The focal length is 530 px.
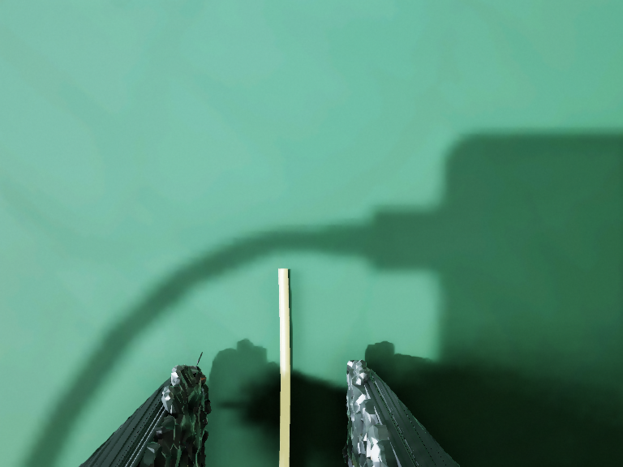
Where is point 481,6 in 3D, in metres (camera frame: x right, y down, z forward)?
(0.037, -0.049, 0.115)

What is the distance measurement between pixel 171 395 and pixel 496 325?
6.8cm

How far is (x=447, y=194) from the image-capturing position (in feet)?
0.37

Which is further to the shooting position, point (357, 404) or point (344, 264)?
point (344, 264)

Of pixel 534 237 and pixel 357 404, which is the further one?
pixel 534 237

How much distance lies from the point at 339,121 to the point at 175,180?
0.120 ft

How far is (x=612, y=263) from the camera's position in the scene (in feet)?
0.37

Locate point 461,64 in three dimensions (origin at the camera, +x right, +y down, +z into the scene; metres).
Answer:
(0.032, -0.036, 0.114)

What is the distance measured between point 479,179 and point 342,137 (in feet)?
0.10

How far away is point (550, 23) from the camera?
0.12 metres

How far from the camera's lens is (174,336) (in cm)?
10.8

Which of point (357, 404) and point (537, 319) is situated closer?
point (357, 404)

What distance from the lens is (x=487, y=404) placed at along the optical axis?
4.32 inches

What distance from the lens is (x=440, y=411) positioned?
0.358ft

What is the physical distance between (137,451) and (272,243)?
0.05m

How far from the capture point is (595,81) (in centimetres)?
11.5

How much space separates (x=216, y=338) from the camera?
0.356 feet

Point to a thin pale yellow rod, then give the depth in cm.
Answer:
(285, 319), 10.7 cm
